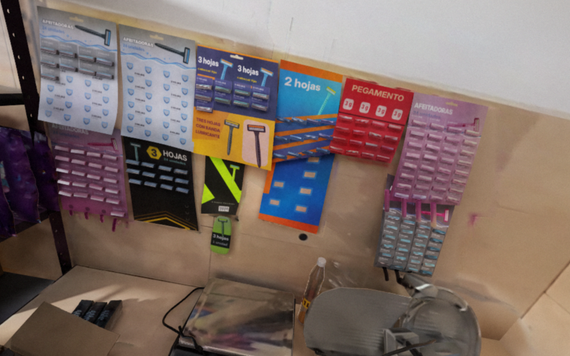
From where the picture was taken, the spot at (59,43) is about 607mm away.
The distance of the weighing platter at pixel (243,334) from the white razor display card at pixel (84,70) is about 884mm.
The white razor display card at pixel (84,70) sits 614mm from the camera.
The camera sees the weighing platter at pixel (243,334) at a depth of 687mm.
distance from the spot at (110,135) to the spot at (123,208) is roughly 253mm
